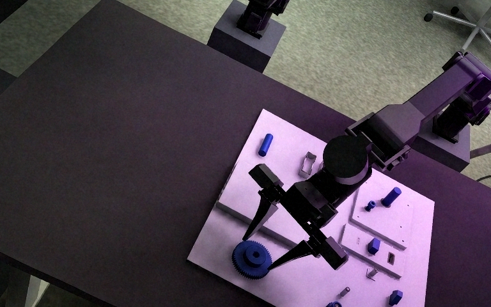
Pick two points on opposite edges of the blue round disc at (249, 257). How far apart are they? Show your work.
Physical size ≈ 6.2 cm
Endpoints: (237, 245), (266, 274)
Size in pixels = √((266 - 237)² + (274 - 245)²) = 41 px
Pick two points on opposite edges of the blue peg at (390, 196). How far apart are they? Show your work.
Physical size ≈ 4.3 cm
Endpoints: (383, 204), (399, 188)
Size in pixels = √((399 - 383)² + (204 - 188)²) = 23 px
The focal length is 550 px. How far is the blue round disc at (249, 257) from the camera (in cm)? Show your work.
Distance from the camera = focal length × physical size / size in pixels = 550 × 6.2 / 41 = 83.2 cm
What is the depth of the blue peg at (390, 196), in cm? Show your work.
Distance from the camera = focal length × physical size / size in pixels = 550 × 4.3 / 23 = 102.8 cm
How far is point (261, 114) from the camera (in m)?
1.06
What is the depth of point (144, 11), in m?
2.56
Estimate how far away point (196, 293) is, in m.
0.78
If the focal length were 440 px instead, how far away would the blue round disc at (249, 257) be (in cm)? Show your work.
Distance from the camera = focal length × physical size / size in pixels = 440 × 6.2 / 41 = 66.5 cm
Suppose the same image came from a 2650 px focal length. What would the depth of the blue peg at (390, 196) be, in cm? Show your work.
Distance from the camera = focal length × physical size / size in pixels = 2650 × 4.3 / 23 = 495.4 cm
